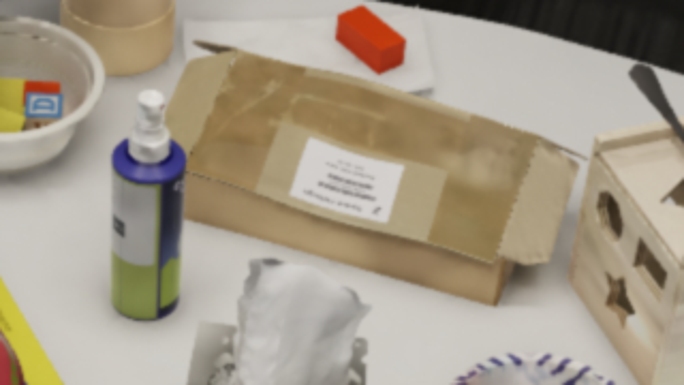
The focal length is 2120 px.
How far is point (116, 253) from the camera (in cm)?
149.5
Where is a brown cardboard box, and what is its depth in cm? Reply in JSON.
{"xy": [377, 180], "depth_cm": 158.4}
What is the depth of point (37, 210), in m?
1.61
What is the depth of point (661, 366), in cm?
149.2
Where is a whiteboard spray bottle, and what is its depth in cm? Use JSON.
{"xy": [135, 221], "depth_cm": 146.4}
